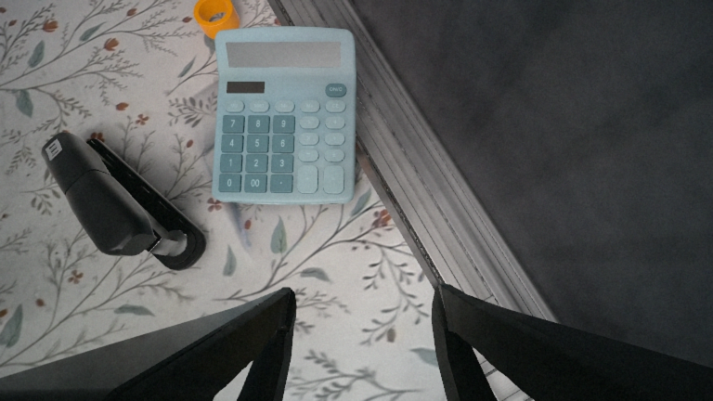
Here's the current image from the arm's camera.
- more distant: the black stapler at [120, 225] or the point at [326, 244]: The point at [326, 244].
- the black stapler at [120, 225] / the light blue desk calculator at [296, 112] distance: 14.9 centimetres.
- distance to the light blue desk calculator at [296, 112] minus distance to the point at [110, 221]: 6.5 centimetres.
